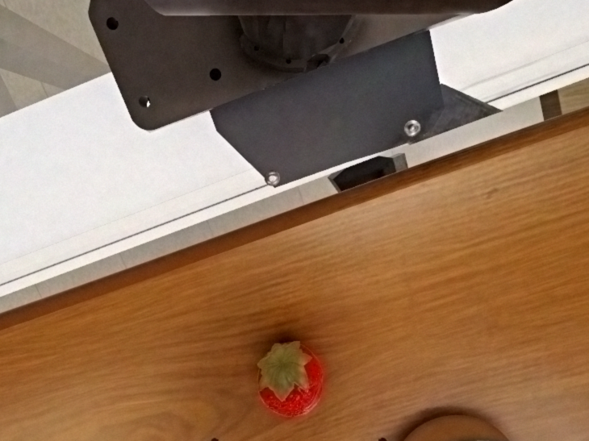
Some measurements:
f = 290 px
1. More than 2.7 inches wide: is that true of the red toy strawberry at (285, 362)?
No.
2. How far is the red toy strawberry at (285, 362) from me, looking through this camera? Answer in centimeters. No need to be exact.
17
